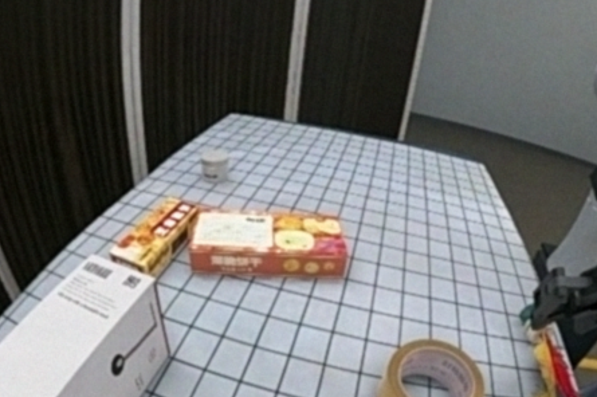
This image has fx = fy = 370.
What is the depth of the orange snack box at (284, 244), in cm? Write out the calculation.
True size ≈ 19.9 cm
Opposite edges: (190, 240), (346, 247)
Apparent size = √((346 - 190)² + (247 - 240)²) = 156 px
Distance from the camera = focal length × true size / apparent size = 370 × 19.9 / 156 = 47.2 cm
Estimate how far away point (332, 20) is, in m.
1.234
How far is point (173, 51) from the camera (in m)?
0.956
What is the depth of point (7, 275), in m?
0.946
